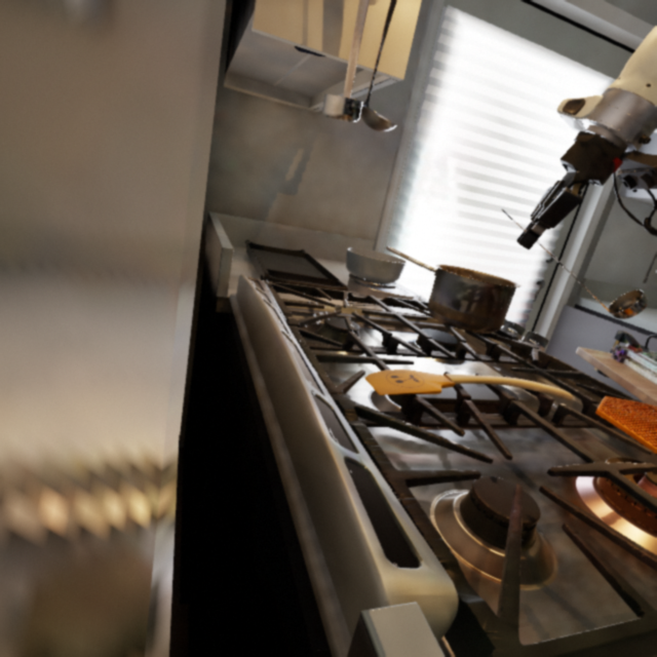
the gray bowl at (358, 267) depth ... 113.6 centimeters
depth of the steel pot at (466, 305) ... 80.4 centimeters
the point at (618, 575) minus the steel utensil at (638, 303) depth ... -35.5 centimeters
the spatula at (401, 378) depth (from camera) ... 51.6 centimeters
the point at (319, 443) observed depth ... 31.6 centimeters
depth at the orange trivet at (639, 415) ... 55.5 centimeters
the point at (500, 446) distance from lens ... 41.7 centimeters
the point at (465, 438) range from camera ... 57.0 centimeters
